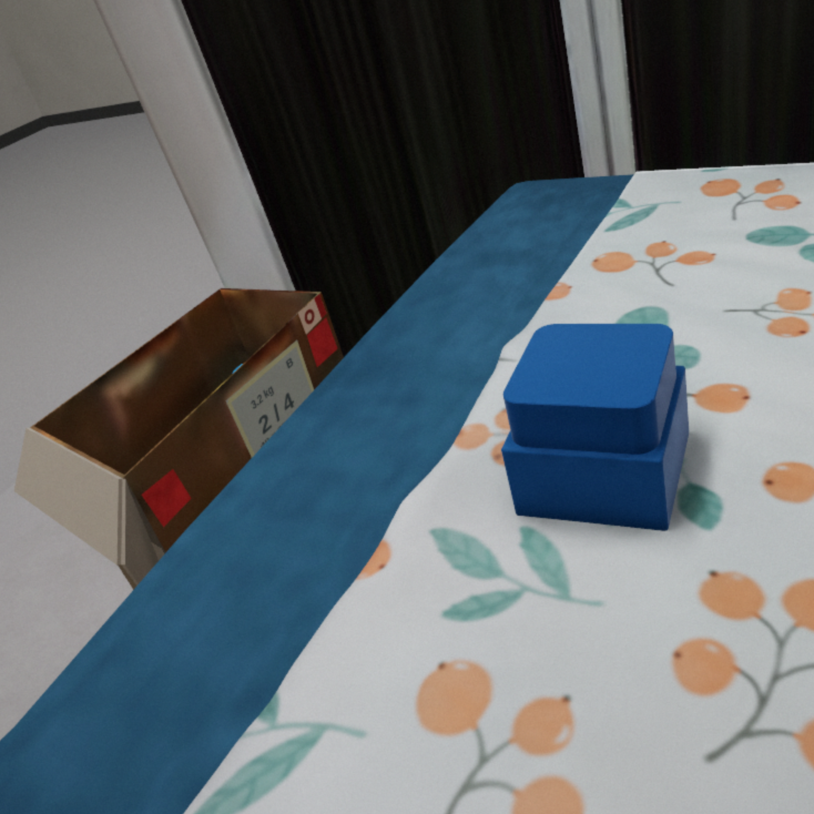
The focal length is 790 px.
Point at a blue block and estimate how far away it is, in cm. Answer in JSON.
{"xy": [607, 420], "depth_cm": 29.0}
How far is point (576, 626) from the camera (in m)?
0.28
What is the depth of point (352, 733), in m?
0.27
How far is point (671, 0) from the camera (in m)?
0.58
